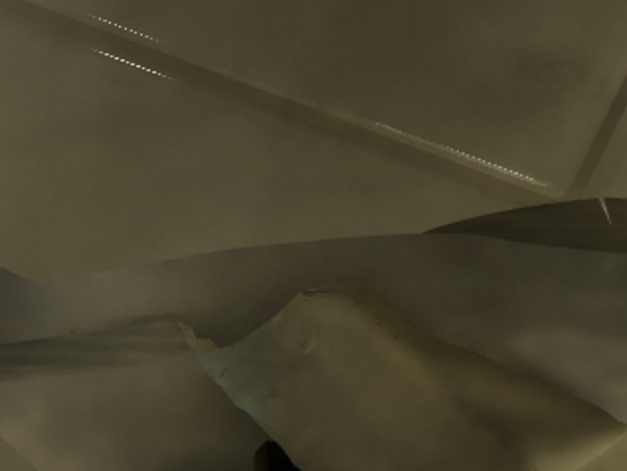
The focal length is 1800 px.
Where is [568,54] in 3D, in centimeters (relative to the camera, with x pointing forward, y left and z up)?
(22.9, -3.2, 2.3)

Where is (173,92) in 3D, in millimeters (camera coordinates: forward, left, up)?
(230, 18, 18)

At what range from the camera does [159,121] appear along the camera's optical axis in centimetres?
23.1

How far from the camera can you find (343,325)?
136mm

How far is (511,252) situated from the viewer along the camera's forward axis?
0.145 metres

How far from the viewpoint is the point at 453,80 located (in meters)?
0.230

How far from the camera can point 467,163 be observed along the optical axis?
0.770 feet

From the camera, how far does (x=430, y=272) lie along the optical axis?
0.484ft

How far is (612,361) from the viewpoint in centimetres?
14.0

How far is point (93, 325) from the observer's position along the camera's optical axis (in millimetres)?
151

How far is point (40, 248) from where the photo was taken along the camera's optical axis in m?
0.237
